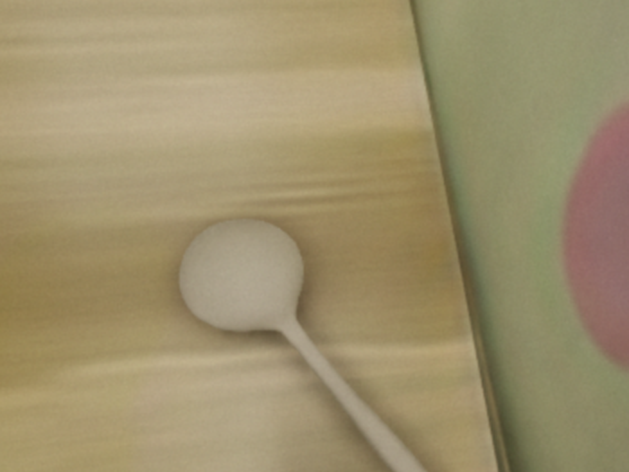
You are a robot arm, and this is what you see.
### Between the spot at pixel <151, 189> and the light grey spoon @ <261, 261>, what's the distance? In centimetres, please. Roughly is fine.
about 5 cm

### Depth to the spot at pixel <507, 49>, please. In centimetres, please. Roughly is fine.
about 14 cm

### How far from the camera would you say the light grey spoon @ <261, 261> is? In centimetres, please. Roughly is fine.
about 17 cm

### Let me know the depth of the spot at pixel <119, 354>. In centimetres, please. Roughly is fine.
about 17 cm

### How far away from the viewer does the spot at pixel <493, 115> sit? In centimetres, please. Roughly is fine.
about 15 cm

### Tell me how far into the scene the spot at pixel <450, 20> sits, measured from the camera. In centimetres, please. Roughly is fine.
about 18 cm

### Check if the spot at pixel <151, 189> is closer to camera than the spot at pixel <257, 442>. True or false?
false

